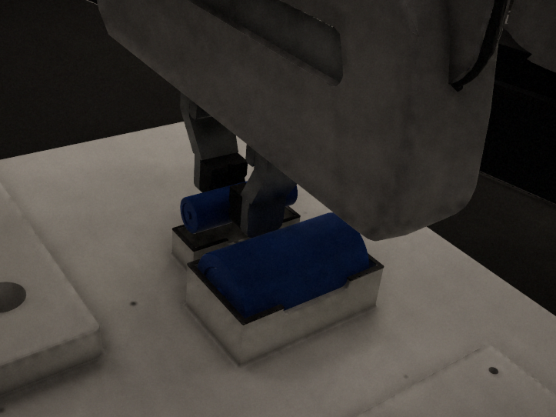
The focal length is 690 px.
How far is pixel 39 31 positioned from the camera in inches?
20.80

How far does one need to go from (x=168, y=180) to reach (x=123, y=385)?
0.447 ft

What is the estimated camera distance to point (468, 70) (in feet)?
0.559

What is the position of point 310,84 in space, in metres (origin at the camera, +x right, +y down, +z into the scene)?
(0.009, -0.036, 0.200)

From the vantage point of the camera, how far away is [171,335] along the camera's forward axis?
25.5 cm

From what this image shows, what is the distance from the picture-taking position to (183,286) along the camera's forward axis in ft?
0.913

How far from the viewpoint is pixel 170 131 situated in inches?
15.41

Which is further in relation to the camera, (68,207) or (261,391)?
(68,207)

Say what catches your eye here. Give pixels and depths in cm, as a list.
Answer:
- large blue cylinder [325, 244]: 25.7 cm
- thin blue rod [202, 208]: 27.4 cm

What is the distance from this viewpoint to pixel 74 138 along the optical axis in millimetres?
391

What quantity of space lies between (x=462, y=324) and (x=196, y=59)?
14.6cm

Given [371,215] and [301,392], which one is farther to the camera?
[301,392]

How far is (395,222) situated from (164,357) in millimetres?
104

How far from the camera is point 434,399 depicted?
0.228m

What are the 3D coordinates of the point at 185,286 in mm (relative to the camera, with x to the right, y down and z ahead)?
(-37, 31, 279)

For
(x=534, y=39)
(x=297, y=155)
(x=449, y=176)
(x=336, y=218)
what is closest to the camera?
(x=449, y=176)

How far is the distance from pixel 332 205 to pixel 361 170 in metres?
0.019

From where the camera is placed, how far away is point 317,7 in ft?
0.620
